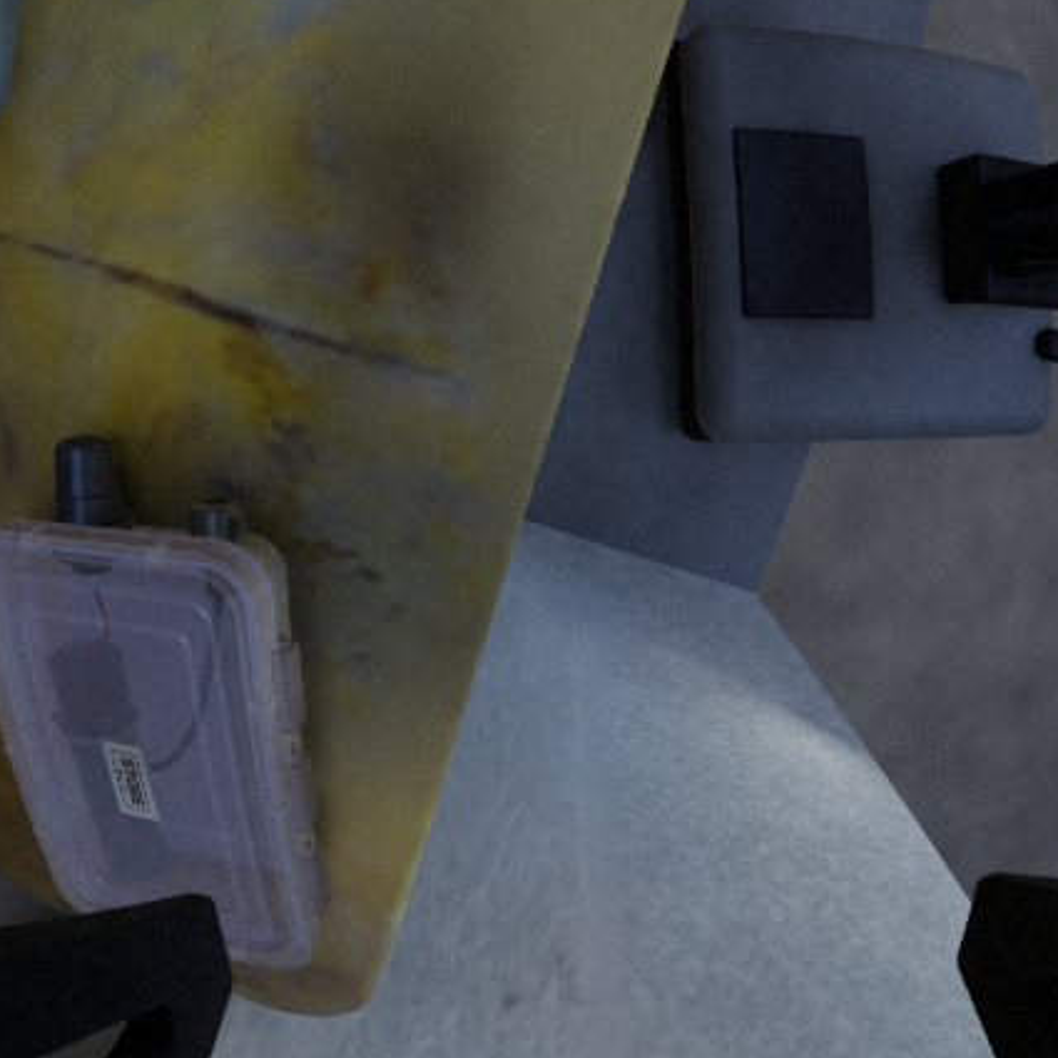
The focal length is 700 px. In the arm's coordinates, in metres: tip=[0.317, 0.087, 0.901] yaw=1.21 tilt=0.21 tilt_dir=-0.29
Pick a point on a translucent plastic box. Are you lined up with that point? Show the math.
Translucent plastic box: at (135, 807)
Spot straight below the gripper: (544, 384)
Gap right in the image ≈ -0.093 m
Gap up in the image ≈ -0.026 m
Image right, in the arm's axes = (cos(yaw), sin(yaw)) = (cos(1.21), sin(1.21)) = (0.353, 0.936)
Image up, in the arm's axes = (-sin(yaw), cos(yaw)) = (-0.936, 0.353)
Move = gap right × image right + gap up × image up = -0.093 × (0.353, 0.936) + (-0.026) × (-0.936, 0.353) = (-0.008, -0.096) m
New position = tip + move = (0.317, 0.087) + (-0.008, -0.096) = (0.309, -0.009) m
Distance to move = √((-0.008)² + (-0.096)²) = 0.096 m
Lined up (within 0.02 m)? 0.096 ≥ 0.02, so no
